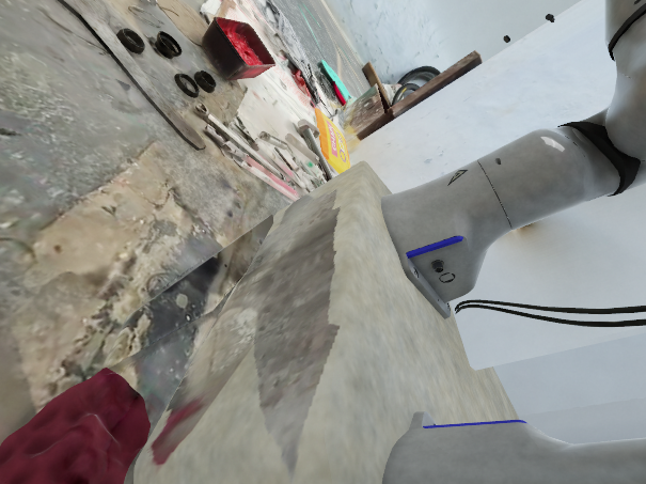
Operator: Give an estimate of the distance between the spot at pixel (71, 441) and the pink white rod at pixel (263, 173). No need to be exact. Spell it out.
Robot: Forty-four centimetres.
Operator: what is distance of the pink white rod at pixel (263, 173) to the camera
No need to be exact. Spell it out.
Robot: Fifty-six centimetres.
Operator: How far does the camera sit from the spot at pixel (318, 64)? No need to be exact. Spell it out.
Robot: One hundred twenty-eight centimetres.
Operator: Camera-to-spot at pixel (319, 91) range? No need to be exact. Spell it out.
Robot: One hundred fourteen centimetres.
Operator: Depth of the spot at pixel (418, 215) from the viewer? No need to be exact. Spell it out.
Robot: Forty centimetres.
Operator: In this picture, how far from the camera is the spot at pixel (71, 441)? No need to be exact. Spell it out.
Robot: Twenty-one centimetres.
